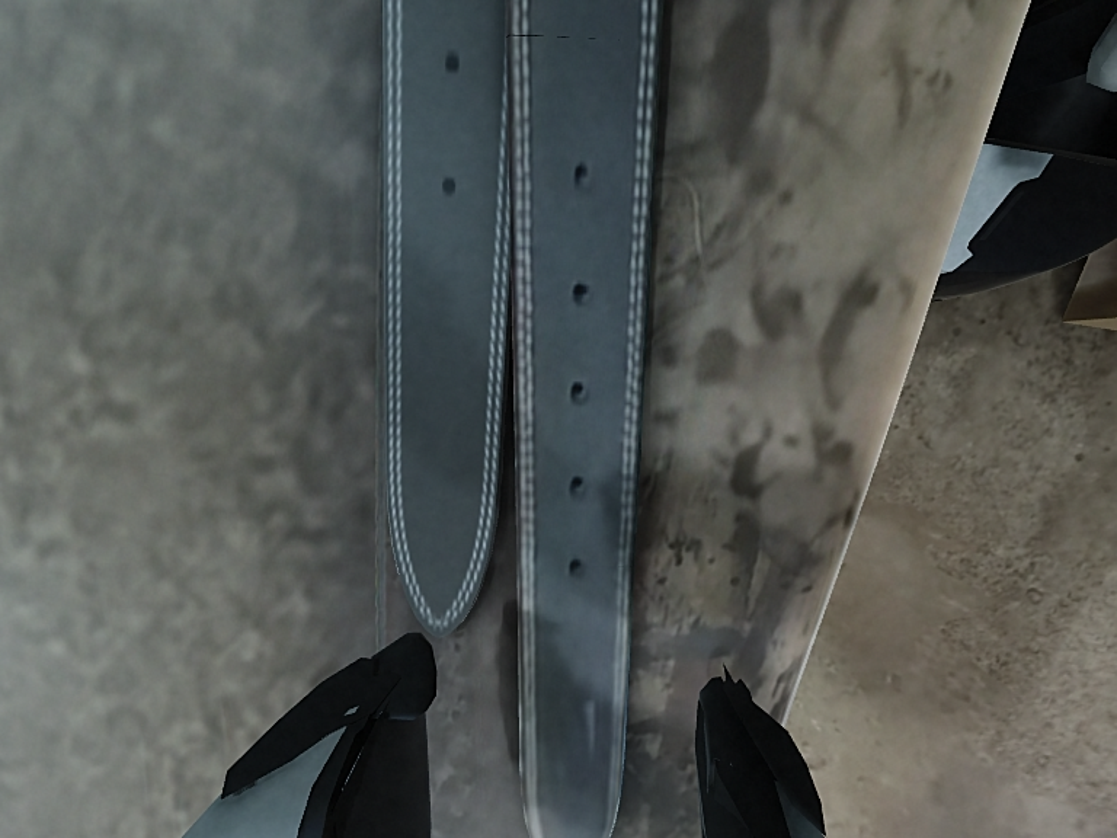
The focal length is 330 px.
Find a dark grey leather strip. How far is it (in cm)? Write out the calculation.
Pixel: (578, 556)
Edge pixels: (513, 419), (642, 419)
Apparent size = 642 - 513 = 129 px
Real size ~ 3.4 cm
Distance = focal length * real size / apparent size = 330 * 3.4 / 129 = 8.7 cm
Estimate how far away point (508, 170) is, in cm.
8.0
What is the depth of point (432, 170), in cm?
8.1
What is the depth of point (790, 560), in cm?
9.7
